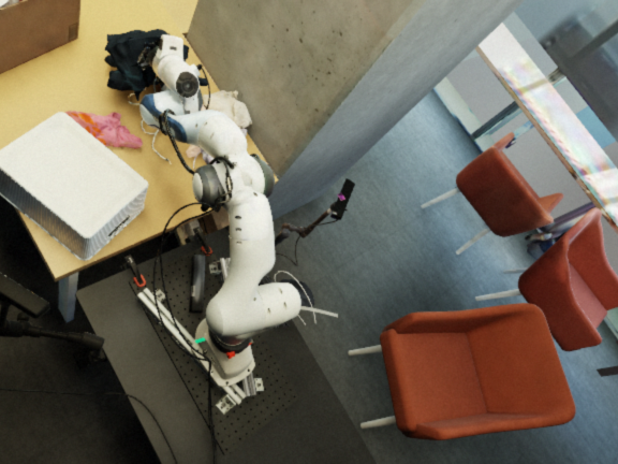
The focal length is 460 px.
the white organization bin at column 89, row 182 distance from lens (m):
1.36
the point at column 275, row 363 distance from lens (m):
1.55
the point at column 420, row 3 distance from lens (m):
1.20
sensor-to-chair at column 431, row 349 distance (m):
2.27
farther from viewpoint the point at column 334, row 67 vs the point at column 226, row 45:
point at column 226, row 45
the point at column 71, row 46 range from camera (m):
1.69
